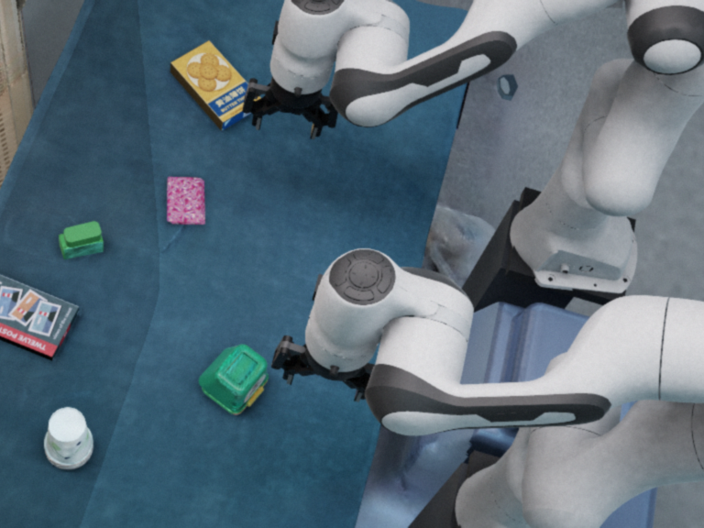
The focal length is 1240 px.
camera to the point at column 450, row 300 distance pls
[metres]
1.38 m.

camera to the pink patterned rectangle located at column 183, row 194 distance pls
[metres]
2.07 m.

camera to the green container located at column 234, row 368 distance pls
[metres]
1.88 m.

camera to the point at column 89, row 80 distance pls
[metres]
2.14 m.

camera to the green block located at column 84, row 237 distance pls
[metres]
1.95 m.

